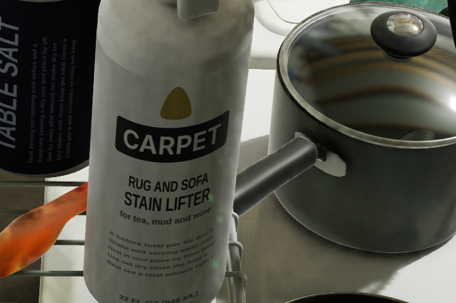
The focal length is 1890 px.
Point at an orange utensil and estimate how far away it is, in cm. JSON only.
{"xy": [11, 256], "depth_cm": 105.2}
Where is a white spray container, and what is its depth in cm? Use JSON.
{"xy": [146, 84], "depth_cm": 93.7}
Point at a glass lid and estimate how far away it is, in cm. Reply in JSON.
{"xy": [360, 87], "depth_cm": 149.5}
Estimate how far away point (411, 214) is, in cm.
151.8
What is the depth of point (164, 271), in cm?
100.8
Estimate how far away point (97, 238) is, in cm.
101.5
